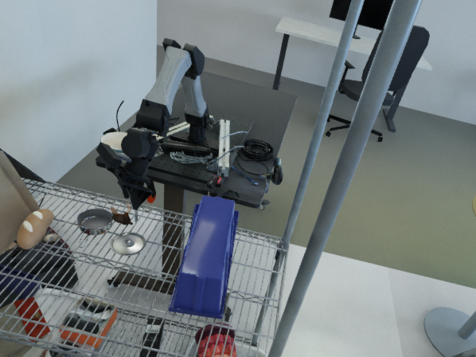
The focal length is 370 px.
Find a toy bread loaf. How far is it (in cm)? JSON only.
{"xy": [27, 232], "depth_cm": 96.5}
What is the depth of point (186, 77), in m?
1.145
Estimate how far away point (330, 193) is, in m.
0.482
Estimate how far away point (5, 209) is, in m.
0.978
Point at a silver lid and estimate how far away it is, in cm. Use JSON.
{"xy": [122, 242], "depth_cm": 105.4}
